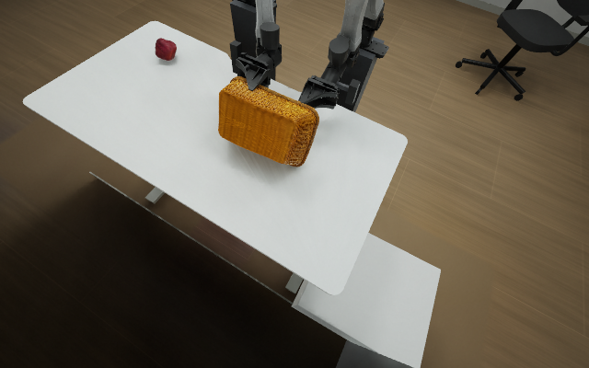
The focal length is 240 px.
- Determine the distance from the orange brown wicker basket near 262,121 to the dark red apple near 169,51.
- approximately 58.9 cm
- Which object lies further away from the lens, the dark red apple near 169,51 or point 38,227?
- point 38,227
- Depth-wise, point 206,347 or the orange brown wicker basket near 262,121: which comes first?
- the orange brown wicker basket near 262,121
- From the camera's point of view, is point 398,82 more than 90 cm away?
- yes
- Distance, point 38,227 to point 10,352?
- approximately 61.0 cm
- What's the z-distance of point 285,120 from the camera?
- approximately 60.3 cm
